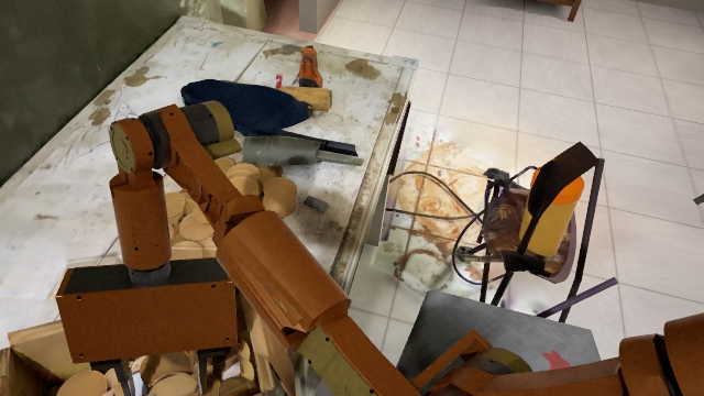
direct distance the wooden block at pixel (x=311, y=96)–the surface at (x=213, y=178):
65.0 centimeters
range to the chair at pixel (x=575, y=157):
102.2 centimeters
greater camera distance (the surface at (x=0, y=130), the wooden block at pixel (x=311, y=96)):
the wooden block at pixel (x=311, y=96)
